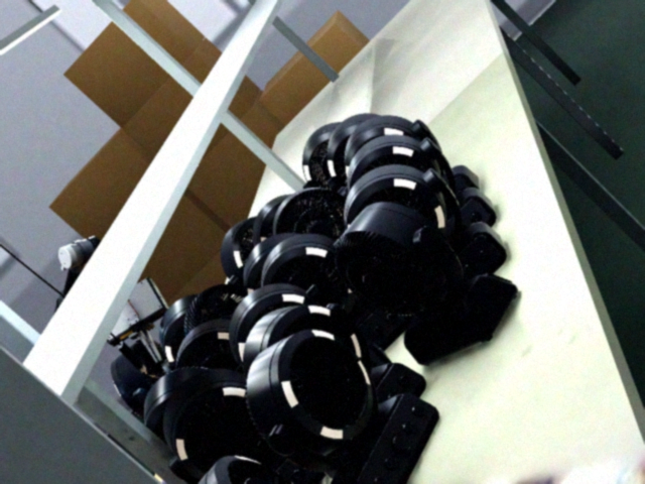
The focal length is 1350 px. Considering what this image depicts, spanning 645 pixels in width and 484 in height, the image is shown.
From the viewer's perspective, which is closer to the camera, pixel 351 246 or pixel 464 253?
pixel 351 246

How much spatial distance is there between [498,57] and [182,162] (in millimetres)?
1257

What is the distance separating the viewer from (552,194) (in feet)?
7.87

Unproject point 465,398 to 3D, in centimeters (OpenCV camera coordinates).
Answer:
(21.3, 23.4, 201.7)

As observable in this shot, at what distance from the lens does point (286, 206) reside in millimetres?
2856

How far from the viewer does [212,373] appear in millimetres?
2263

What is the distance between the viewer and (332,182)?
3.02m

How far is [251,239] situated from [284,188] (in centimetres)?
176.2

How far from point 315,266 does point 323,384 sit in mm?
539

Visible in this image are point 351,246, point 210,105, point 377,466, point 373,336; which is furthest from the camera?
point 210,105

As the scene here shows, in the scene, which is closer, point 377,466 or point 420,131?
point 377,466

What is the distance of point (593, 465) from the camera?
155.7 cm

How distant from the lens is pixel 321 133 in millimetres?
3178

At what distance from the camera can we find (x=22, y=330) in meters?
2.30

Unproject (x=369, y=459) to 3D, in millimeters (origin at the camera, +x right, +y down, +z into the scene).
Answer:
(68, 314, 1954)

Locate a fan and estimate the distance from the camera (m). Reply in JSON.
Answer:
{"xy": [358, 259], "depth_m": 2.124}

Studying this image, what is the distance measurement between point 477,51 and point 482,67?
22.2 cm

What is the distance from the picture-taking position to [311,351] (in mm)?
1975
